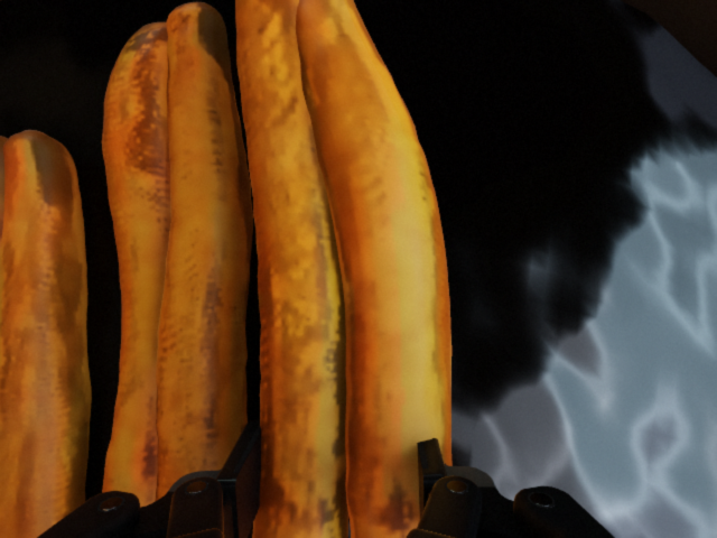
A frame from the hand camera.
Relative to my fingers, the fried dough stick @ [182, 318] is on my left.
To aim directly at the fried dough stick @ [182, 318], the end effector must shift, in its own camera frame, up.
